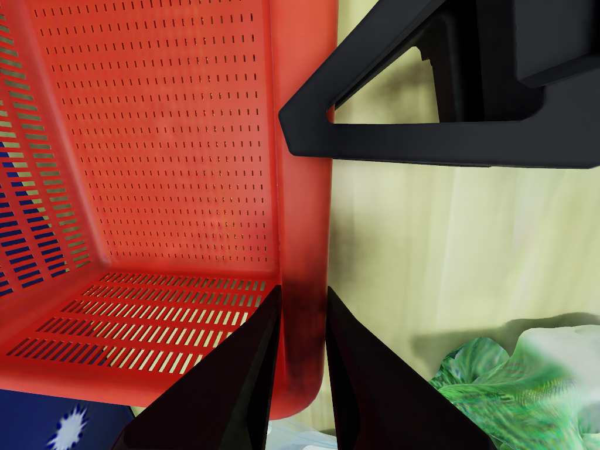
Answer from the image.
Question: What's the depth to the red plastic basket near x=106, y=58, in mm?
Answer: ~155 millimeters

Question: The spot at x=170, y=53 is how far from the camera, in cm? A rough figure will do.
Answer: ~15 centimeters

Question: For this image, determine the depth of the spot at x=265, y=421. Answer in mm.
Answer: ~73 millimeters

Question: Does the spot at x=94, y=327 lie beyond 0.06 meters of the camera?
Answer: Yes

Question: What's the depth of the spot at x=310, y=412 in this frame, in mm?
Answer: ~263 millimeters

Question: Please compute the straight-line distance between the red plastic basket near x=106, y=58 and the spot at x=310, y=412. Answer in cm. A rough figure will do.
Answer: ~43 centimeters

